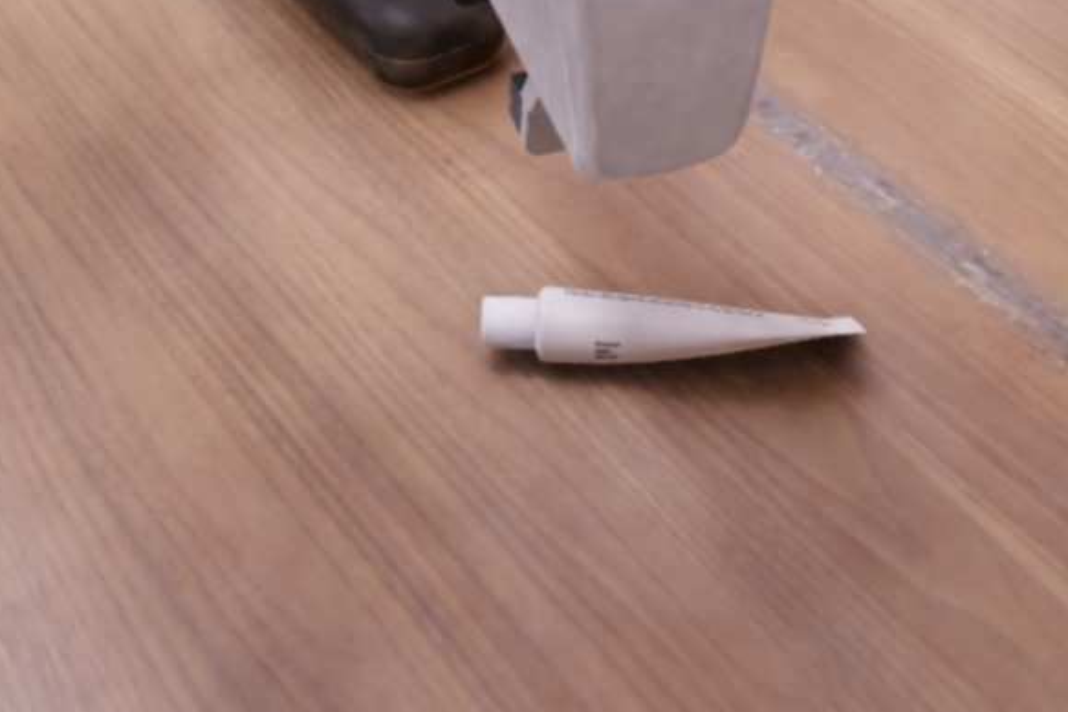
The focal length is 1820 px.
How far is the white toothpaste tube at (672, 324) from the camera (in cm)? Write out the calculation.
Physical size ≈ 10.5 cm
Opposite edges: (535, 324), (858, 324)
Size in the image = 858 - 535 = 323 px
Distance = focal length · physical size / size in the image = 1820 · 10.5 / 323 = 59.2 cm
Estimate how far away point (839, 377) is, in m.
0.59
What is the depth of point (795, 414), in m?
0.58
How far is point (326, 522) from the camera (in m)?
0.54
